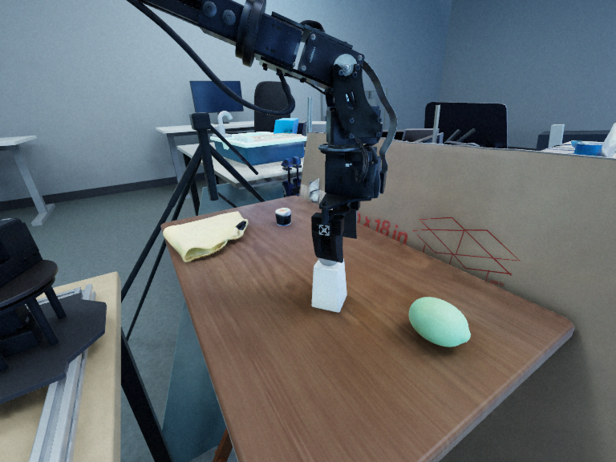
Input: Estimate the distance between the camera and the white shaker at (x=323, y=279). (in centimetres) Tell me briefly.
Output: The depth of the white shaker at (x=323, y=279) is 32.2 cm.
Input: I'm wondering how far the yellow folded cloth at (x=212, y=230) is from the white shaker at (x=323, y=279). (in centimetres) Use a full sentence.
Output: The white shaker at (x=323, y=279) and the yellow folded cloth at (x=212, y=230) are 28.6 cm apart.
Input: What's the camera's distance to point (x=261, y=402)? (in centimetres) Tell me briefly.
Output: The camera sees point (x=261, y=402) at a depth of 23.5 cm.
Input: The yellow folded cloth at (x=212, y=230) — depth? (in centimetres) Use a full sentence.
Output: The depth of the yellow folded cloth at (x=212, y=230) is 52.5 cm.
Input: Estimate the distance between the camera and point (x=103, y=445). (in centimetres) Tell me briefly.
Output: The camera is separated from point (x=103, y=445) by 23.2 cm.
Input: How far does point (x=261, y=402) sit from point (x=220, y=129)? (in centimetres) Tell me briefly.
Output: The distance from point (x=220, y=129) to point (x=261, y=402) is 115.1 cm.
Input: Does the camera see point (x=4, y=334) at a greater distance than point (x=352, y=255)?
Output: no
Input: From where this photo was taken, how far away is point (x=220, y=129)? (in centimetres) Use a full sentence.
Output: Relative to the camera, point (x=220, y=129) sits at a depth of 118.7 cm.
